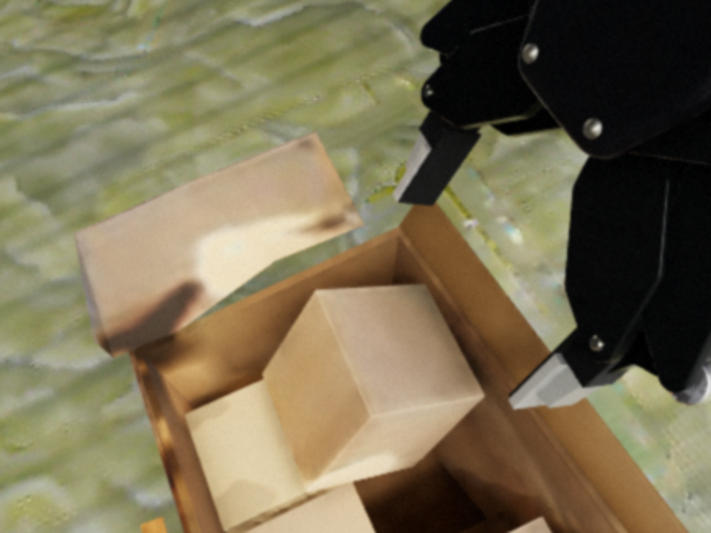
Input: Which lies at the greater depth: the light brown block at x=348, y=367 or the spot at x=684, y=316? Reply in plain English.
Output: Between the light brown block at x=348, y=367 and the spot at x=684, y=316, the object deeper in the scene is the light brown block at x=348, y=367.
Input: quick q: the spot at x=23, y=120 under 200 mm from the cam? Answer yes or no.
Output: No.
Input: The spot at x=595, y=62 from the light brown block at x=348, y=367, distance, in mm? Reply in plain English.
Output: In the real scene, the spot at x=595, y=62 and the light brown block at x=348, y=367 are separated by 135 mm, point to point.
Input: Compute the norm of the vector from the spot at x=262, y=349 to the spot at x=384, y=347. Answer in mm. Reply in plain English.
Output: As the crow flies, the spot at x=262, y=349 to the spot at x=384, y=347 is 91 mm.
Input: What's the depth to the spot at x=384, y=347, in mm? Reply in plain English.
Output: The range from the camera to the spot at x=384, y=347 is 278 mm.
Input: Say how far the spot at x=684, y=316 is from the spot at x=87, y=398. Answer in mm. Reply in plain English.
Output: The distance from the spot at x=684, y=316 to the spot at x=87, y=398 is 379 mm.
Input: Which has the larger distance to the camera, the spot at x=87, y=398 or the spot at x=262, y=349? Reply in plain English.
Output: For the spot at x=87, y=398 versus the spot at x=262, y=349, the deeper object is the spot at x=87, y=398.
